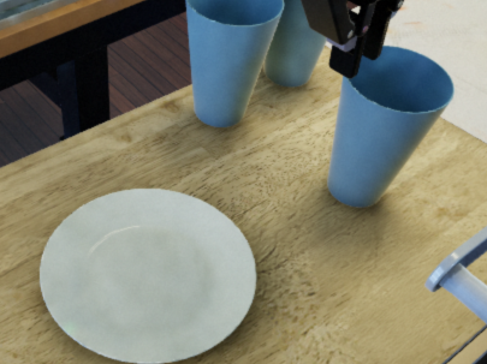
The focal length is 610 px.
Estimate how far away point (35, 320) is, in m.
0.475
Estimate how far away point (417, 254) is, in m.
0.544
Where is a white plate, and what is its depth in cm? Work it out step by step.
Pixel: (153, 272)
Endpoints: (39, 276), (256, 276)
Span in the image = 256 − 39 = 217 px
True span ≈ 17.1 cm
Depth = focal length × true span ÷ span in the image = 610 × 17.1 ÷ 217 = 48.1 cm
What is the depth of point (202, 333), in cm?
46.4
